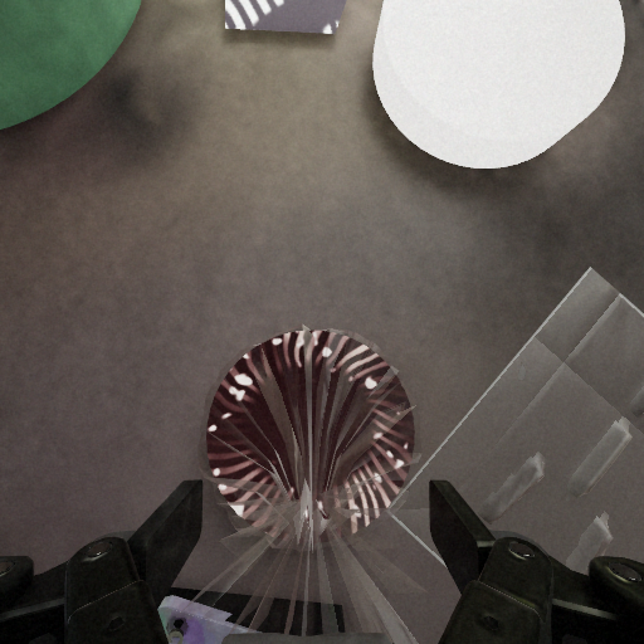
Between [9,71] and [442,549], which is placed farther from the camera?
[9,71]

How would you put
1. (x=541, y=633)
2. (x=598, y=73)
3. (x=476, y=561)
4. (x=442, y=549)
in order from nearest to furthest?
(x=541, y=633)
(x=476, y=561)
(x=442, y=549)
(x=598, y=73)

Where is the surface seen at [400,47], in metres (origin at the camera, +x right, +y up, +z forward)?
(0.068, 0.238, 0.257)

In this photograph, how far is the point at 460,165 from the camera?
29.2 cm

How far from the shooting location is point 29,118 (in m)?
0.281

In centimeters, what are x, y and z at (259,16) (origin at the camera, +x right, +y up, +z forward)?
(-5.9, 29.1, 28.3)

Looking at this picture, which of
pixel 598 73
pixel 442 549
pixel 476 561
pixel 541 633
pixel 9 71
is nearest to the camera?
pixel 541 633

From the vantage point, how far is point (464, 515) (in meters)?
0.090

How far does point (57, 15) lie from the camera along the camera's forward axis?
0.234 metres

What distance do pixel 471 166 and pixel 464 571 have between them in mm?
323

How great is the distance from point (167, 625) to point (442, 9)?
0.560 metres

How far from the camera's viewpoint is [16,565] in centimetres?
6.7

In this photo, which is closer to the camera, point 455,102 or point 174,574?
point 174,574

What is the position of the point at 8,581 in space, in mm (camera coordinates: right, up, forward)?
(-66, -55, 62)

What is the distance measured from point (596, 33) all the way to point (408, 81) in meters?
0.179

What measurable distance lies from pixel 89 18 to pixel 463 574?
1.449ft

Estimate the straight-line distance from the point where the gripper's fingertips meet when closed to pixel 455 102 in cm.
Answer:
31.3

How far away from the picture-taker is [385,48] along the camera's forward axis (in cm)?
25.8

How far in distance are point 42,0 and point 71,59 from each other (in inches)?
1.74

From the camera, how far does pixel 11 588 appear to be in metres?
0.062

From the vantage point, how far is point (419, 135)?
280mm

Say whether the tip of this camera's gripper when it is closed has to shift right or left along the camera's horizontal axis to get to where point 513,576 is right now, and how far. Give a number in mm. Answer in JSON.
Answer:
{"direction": "right", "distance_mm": 43}

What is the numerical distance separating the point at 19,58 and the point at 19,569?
0.360 metres

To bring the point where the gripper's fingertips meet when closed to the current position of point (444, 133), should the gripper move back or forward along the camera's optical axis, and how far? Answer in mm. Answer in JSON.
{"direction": "forward", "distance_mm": 136}

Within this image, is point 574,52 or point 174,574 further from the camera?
point 574,52

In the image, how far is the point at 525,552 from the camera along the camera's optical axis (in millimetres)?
69

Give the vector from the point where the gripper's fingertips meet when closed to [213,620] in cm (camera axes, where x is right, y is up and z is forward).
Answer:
(-8.3, -16.3, 10.5)
